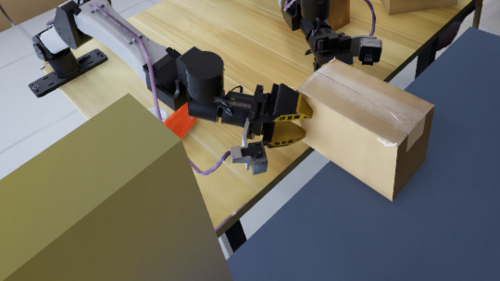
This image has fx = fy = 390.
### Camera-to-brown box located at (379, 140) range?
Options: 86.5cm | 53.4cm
53.4cm

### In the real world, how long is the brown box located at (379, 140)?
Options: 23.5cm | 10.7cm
23.5cm

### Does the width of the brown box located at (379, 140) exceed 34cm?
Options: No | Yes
No

